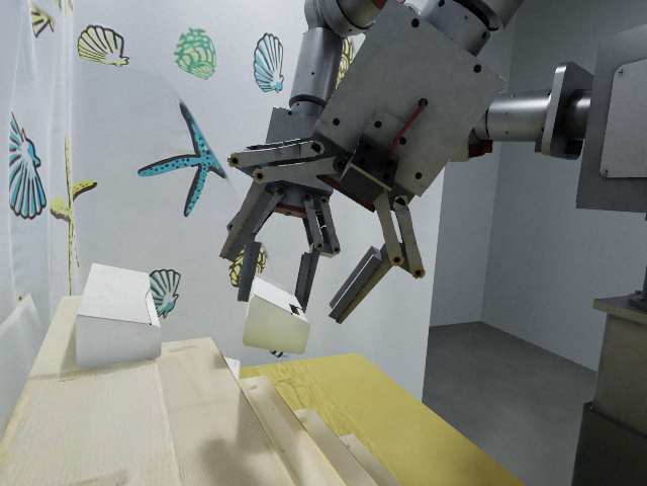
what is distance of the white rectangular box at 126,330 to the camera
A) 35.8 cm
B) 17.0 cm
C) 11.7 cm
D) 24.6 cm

D)

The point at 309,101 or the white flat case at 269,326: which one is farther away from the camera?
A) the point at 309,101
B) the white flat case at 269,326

A)

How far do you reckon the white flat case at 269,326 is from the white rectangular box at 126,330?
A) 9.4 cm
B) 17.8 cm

A)

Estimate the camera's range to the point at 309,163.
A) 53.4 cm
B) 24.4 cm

B)

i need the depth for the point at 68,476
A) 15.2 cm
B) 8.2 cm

A)

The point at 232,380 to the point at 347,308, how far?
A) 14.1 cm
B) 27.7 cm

A)

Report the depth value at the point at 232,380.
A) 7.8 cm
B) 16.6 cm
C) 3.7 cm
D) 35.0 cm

D)

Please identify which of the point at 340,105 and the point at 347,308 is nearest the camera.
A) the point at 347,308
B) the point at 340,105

B)

